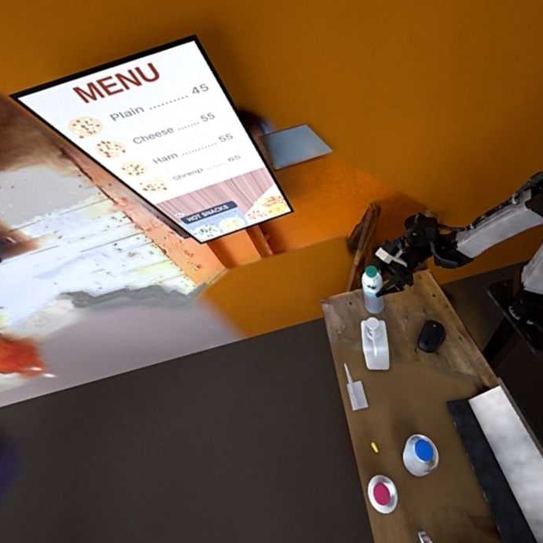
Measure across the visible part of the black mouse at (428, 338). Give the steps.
True size ≈ 9.0 cm
Opposite edges: (423, 350), (437, 321)
Size in the image = √((437 − 423)² + (350 − 321)²) = 32 px
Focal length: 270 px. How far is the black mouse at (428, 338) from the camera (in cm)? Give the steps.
Distance from the camera = focal length × true size ÷ size in the image = 270 × 9.0 ÷ 32 = 75.9 cm
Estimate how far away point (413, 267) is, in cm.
68.5
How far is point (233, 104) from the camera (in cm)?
89.1
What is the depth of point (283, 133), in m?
1.058
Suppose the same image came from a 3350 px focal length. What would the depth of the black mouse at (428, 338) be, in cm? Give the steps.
Distance from the camera = focal length × true size ÷ size in the image = 3350 × 9.0 ÷ 32 = 942.2 cm
